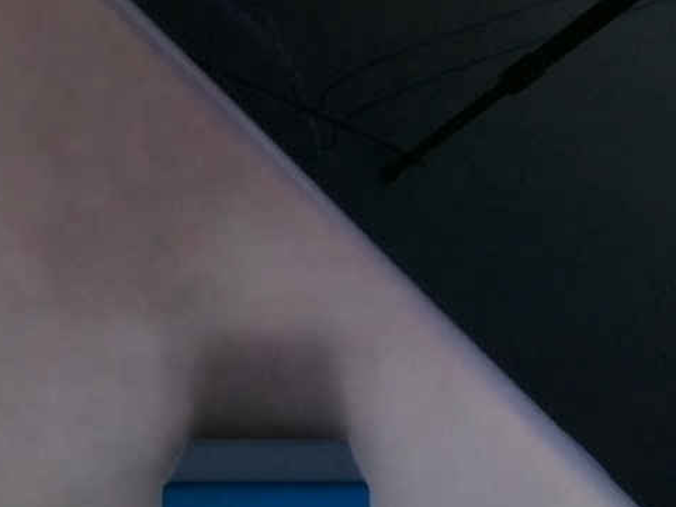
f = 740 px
Along the camera's viewing axis, the surface at (174, 424) is 22.9 centimeters out.
Along the camera's viewing axis, the surface at (94, 256) is 22.8 centimeters out.
Along the camera's viewing axis, the surface at (569, 14) is 102.5 centimeters out.
Along the camera's viewing axis, the surface at (405, 399) is 23.6 centimeters out.
Along the camera's viewing axis, the surface at (588, 125) is 102.3 centimeters out.
Along the camera's viewing axis, the surface at (423, 224) is 99.9 centimeters out.
Judging by eye, the surface at (470, 431) is 23.7 centimeters from the camera.
distance from the surface at (174, 424) to the surface at (569, 14) is roughly 95.9 centimeters
